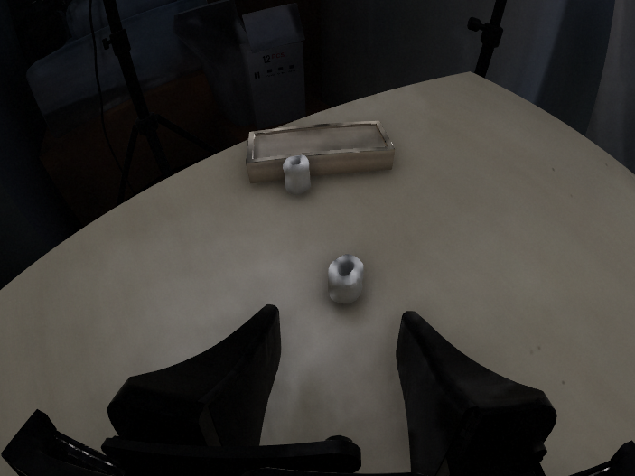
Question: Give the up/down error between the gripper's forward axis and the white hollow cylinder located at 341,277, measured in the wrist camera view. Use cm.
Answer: Up: 0.4 cm

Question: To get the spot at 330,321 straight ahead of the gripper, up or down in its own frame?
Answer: Down

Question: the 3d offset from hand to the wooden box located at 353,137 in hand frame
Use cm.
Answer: Right: 0.8 cm, up: 7.0 cm and forward: 15.6 cm

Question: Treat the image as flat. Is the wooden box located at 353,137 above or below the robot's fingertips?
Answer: Above

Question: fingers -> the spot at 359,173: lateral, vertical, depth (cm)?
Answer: Right: 1.2 cm, up: 4.2 cm and forward: 14.4 cm

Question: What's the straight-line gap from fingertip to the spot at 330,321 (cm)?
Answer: 4.6 cm

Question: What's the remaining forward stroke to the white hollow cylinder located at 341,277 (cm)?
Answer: 3.7 cm

